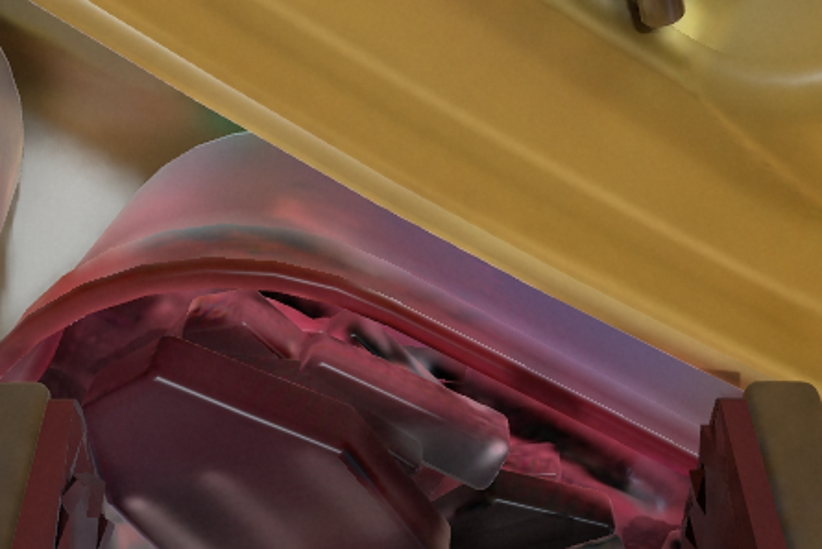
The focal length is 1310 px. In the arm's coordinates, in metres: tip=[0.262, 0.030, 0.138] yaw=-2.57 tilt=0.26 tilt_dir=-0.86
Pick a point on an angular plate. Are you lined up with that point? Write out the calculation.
Angular plate: pixel (278, 538)
Going straight down, the gripper lands at: (416, 41)
Offset right in the picture ≈ -0.017 m
Offset up in the picture ≈ -0.050 m
Picture right, in the arm's axes = (cos(yaw), sin(yaw)) = (cos(-2.57), sin(-2.57)) = (-0.841, -0.541)
Picture up, in the arm's axes = (-sin(yaw), cos(yaw)) = (0.541, -0.841)
Move = offset right · picture right + offset up · picture up = -0.017 · (-0.841, -0.541) + (-0.050) · (0.541, -0.841) = (-0.013, 0.051) m
Goal = tip + move = (0.262, 0.030) + (-0.013, 0.051) = (0.249, 0.081) m
Length of the move = √((-0.013)² + 0.051²) = 0.053 m
Lined up (within 0.02 m)? 0.053 ≥ 0.02, so no
